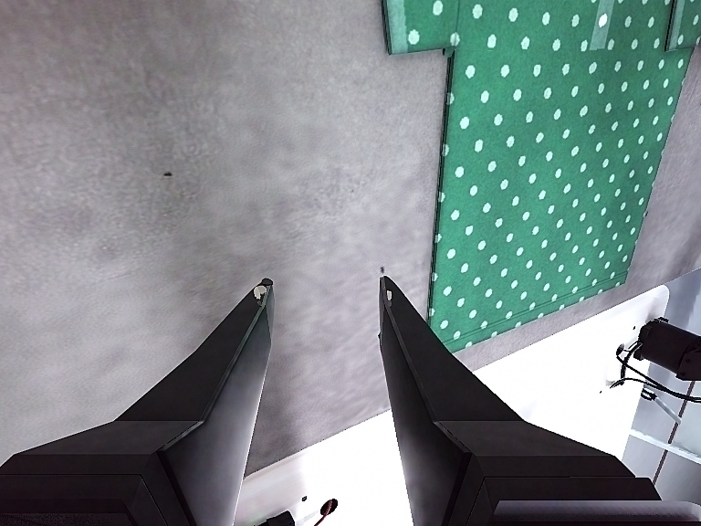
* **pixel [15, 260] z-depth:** 22.7cm
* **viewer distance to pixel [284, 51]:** 26.0cm
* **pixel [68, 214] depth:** 23.2cm
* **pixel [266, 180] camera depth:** 28.3cm
